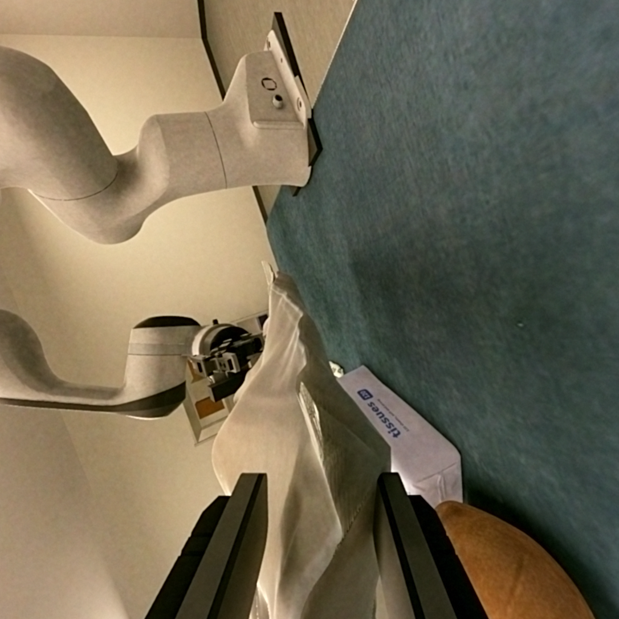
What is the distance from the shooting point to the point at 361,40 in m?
0.251

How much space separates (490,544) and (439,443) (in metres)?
0.112

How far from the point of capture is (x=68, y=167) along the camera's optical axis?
0.324 meters

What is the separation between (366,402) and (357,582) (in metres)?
0.361

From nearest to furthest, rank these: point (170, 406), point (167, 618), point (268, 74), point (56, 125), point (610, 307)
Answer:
point (167, 618)
point (610, 307)
point (56, 125)
point (268, 74)
point (170, 406)

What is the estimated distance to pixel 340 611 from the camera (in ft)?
0.234

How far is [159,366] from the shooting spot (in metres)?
0.471

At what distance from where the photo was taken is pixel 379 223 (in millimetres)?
321

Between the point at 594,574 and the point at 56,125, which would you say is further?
the point at 56,125

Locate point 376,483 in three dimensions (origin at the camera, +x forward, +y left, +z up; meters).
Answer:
(0.071, -0.019, -0.046)

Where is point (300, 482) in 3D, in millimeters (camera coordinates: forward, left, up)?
(76, 2, -49)

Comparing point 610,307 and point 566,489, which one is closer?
point 610,307

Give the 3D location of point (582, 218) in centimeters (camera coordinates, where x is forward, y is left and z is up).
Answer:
(14.2, -16.4, 5.5)

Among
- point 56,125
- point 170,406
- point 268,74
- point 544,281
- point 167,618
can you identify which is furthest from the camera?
point 170,406

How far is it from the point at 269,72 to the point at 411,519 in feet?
1.782

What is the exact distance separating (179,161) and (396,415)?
48.4 cm

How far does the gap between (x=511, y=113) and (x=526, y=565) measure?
0.353 meters

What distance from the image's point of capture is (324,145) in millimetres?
381

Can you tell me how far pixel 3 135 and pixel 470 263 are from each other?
47.8 centimetres

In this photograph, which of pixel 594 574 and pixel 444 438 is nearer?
pixel 594 574

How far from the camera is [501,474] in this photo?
0.893 feet

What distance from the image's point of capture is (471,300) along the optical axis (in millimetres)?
234

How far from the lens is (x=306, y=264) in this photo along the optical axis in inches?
25.26
